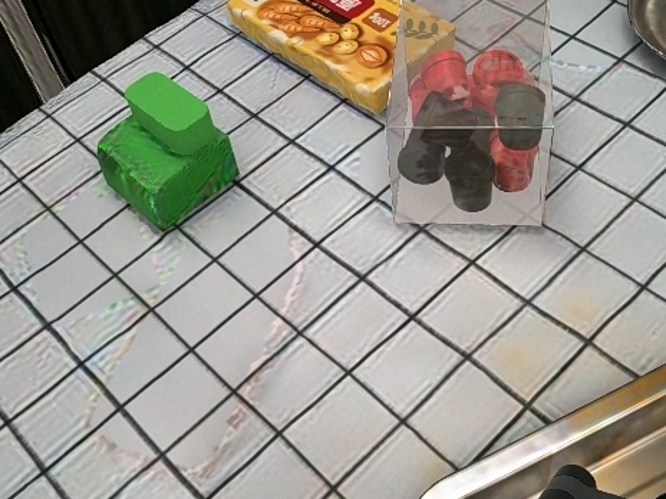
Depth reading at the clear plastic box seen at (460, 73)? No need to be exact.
44 cm.

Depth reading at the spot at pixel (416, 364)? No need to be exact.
42 cm.

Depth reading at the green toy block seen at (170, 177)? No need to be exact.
48 cm.

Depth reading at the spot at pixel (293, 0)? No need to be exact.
59 cm.

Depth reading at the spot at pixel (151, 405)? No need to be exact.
43 cm.

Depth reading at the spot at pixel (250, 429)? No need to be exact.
41 cm.

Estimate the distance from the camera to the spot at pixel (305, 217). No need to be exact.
50 cm.

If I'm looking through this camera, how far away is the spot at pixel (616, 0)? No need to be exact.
58 cm.

